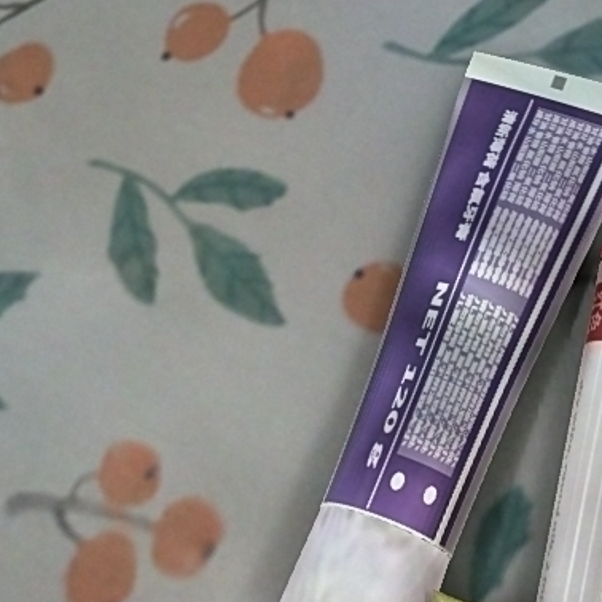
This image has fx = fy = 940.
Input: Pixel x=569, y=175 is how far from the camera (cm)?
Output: 24.2 cm
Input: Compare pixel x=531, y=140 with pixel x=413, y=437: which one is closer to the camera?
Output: pixel x=413, y=437
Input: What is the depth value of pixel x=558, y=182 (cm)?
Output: 24.0 cm
